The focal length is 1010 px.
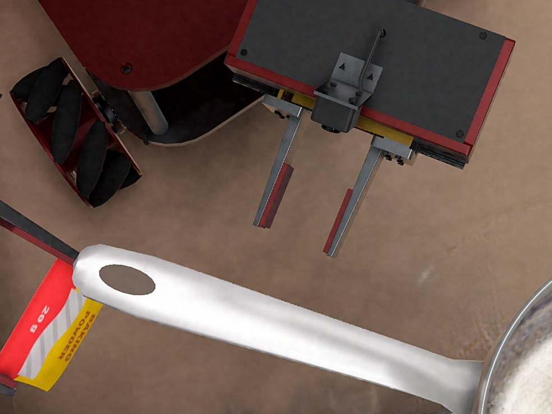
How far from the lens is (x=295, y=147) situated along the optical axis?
630 millimetres

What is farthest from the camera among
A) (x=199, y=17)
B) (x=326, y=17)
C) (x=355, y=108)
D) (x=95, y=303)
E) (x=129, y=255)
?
(x=199, y=17)

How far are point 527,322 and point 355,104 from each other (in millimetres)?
188

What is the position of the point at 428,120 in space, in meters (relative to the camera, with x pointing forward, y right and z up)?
(0.592, 0.090, 0.051)

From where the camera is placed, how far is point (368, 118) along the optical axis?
1.965 feet

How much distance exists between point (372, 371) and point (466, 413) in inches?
1.72

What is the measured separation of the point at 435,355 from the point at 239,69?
0.290 m

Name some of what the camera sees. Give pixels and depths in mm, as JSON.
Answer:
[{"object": "silver saucepan", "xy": [132, 288], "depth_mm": 355}]

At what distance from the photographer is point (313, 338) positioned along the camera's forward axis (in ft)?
1.198

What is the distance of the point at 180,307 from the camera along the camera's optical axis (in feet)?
1.173

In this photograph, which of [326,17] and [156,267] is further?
[326,17]

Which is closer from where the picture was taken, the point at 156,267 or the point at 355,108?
the point at 156,267

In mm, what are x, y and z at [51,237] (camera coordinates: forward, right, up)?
(461, -103, -14)

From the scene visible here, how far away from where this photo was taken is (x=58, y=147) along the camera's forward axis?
1.123 metres

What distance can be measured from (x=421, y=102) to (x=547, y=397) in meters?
0.226

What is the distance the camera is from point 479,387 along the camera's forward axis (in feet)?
1.287

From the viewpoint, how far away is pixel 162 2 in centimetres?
98.5

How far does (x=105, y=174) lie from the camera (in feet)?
3.853
